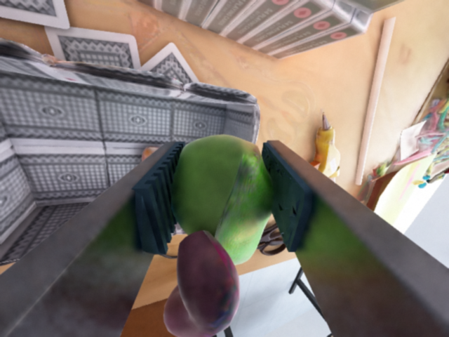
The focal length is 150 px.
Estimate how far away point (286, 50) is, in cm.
15.5
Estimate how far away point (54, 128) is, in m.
0.12
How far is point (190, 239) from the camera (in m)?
0.03
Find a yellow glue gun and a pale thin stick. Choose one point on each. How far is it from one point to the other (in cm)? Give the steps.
Yellow glue gun: at (323, 146), depth ~ 24.5 cm
Pale thin stick: at (378, 79), depth ~ 25.0 cm
Gap in the image plane ~ 14.3 cm
Depth gap = 25.0 - 24.5 = 0.5 cm
Distance = sqrt(gap in the image plane**2 + depth gap**2) = sqrt(14.3**2 + 0.5**2) = 14.3 cm
